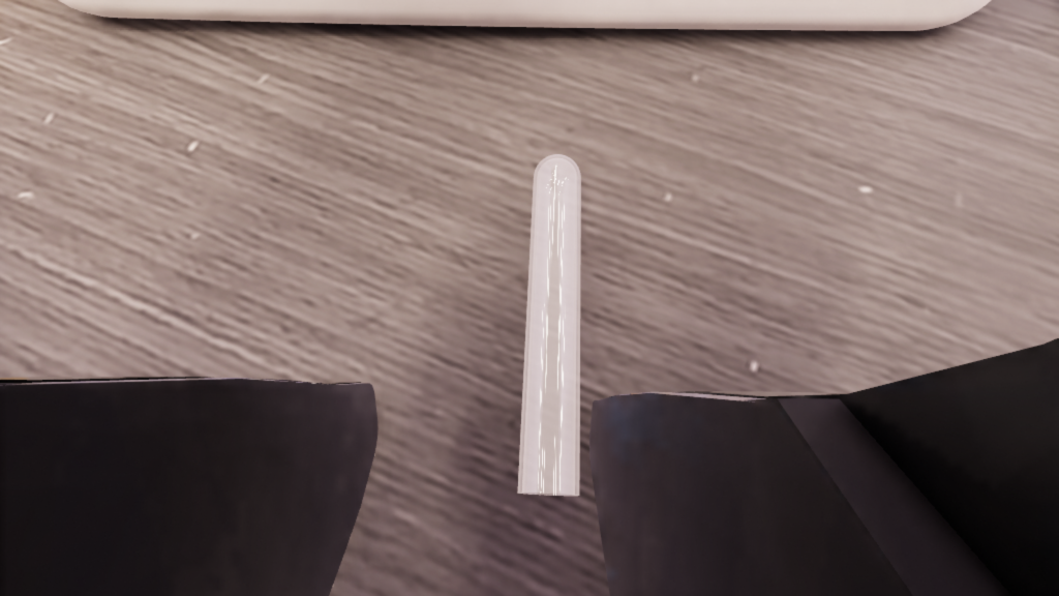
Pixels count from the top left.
- Is the uncapped clear test tube small enough across to fit a 2.6 centimeters opening?
- yes
- Could you estimate how far the uncapped clear test tube is from the camera? Report lengths in cm.
- 10.0 centimeters
- In the real world, how long is the uncapped clear test tube? Report lengths in cm.
- 7.5 centimeters
